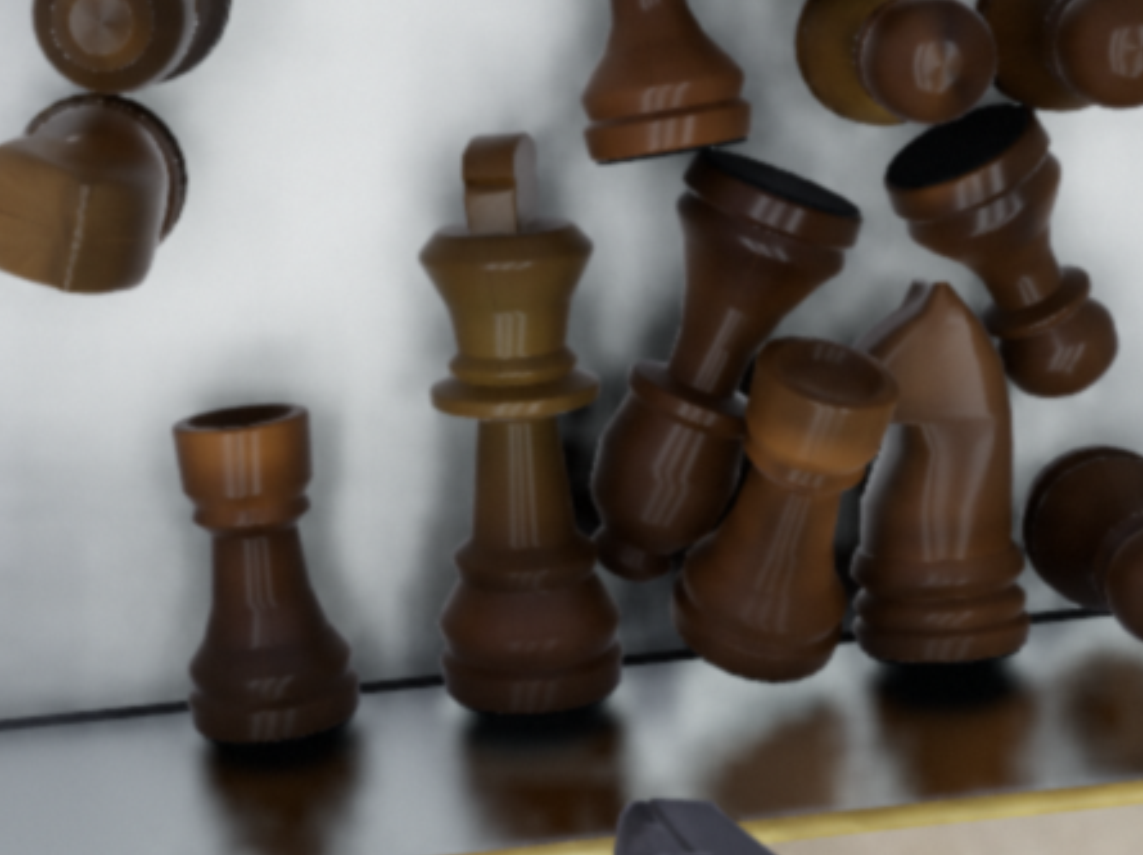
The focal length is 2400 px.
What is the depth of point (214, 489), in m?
0.229
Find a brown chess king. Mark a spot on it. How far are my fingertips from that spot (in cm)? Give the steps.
Where the fingertips would meet: at (270, 765), depth ≈ 14.5 cm
Brown chess king: at (550, 653), depth ≈ 22.7 cm
Ahead = object depth − fingertip depth = 22.7 − 14.5 = 8.2 cm
Right of the fingertips ≈ 2.2 cm
Down from the fingertips ≈ 0.7 cm
Distance = √(ahead² + right² + down²) = √(8.2² + 2.2² + 0.7²) = 8.5 cm
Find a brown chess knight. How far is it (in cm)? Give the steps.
Location: (954, 550)
Edge pixels: (927, 282), (944, 664)
Size in the image = √((944 − 927)² + (664 − 282)²) = 382 px
Real size ≈ 3.6 cm
Depth = focal length × real size / size in the image = 2400 × 3.6 / 382 = 22.6 cm
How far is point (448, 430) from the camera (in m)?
0.242
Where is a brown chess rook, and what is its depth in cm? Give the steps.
Location: (769, 630)
Edge pixels: (735, 674), (845, 344)
Size in the image = √((845 − 735)² + (674 − 344)²) = 348 px
Real size ≈ 3.3 cm
Depth = focal length × real size / size in the image = 2400 × 3.3 / 348 = 22.8 cm
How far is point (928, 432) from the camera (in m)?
0.230
